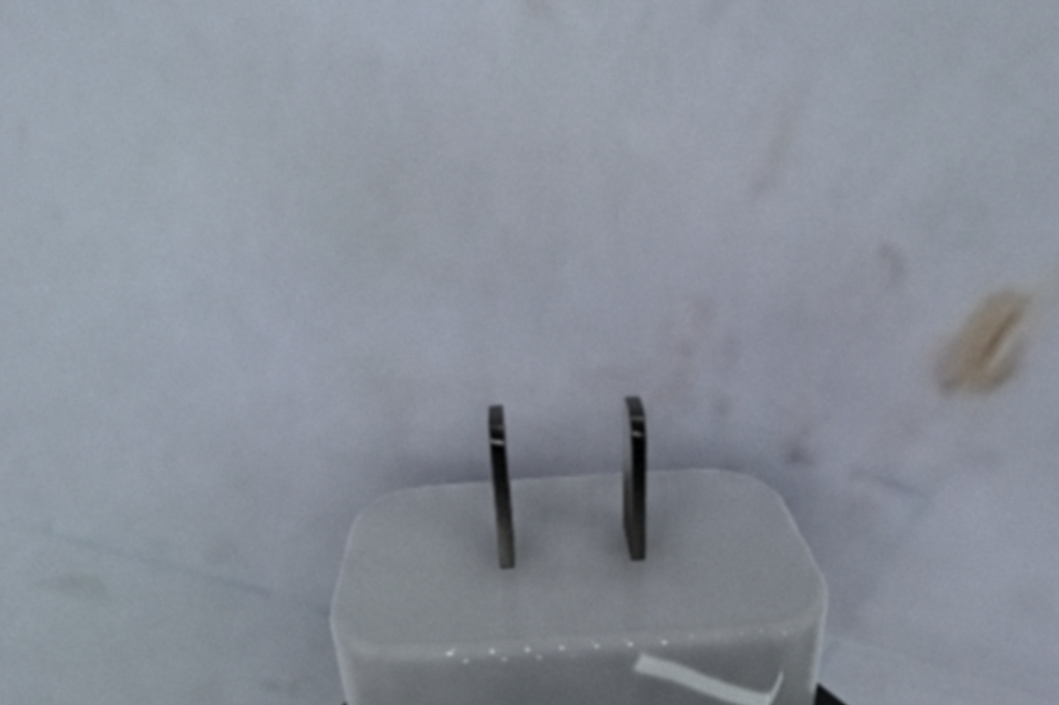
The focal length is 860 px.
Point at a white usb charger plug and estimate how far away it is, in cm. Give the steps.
Pixel: (517, 599)
Opposite edges: (329, 618), (824, 618)
Span in pixels = 824 - 329 = 495 px
Physical span ≈ 4.5 cm
Depth = focal length * physical span / span in pixels = 860 * 4.5 / 495 = 7.8 cm
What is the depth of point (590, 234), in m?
0.109
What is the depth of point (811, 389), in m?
0.119
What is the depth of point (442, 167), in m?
0.105
